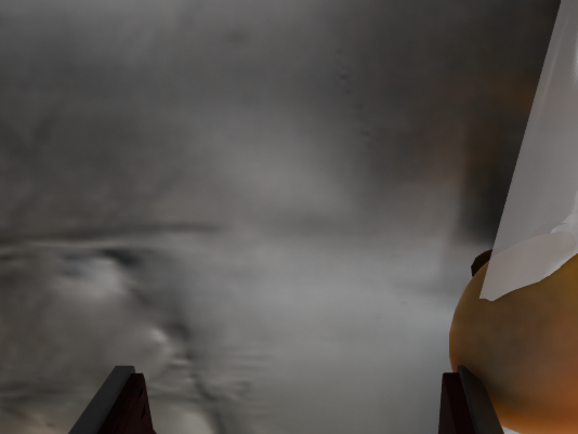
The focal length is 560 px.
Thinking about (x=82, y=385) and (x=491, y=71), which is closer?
(x=491, y=71)

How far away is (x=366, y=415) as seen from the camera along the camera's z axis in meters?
0.179

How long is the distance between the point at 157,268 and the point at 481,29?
0.094 meters

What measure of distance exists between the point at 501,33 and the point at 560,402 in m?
0.065

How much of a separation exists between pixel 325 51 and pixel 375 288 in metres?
0.064

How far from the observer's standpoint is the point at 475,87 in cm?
10.7

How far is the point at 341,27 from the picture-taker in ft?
0.335

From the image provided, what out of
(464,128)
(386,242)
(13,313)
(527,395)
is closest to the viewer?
(527,395)

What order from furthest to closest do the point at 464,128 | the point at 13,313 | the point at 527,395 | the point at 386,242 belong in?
the point at 13,313 → the point at 386,242 → the point at 464,128 → the point at 527,395

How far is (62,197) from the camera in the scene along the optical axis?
0.133 m

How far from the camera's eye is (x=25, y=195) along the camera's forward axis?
13.4cm

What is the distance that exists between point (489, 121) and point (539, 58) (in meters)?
0.015

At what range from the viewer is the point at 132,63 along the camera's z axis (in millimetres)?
111

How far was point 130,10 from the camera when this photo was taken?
104 mm

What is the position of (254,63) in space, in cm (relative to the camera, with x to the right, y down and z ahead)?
(-0.6, -2.9, 10.8)

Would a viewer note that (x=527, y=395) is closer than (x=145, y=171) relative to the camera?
Yes

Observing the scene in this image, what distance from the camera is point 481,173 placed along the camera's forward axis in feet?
0.390

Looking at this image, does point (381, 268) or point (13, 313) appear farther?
point (13, 313)

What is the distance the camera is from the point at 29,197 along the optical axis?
134 mm

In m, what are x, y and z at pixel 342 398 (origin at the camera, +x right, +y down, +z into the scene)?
(0.017, 0.056, 0.174)

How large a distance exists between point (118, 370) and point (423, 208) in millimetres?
71

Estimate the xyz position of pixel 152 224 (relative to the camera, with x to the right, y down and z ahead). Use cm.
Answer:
(-3.1, 0.2, 13.6)
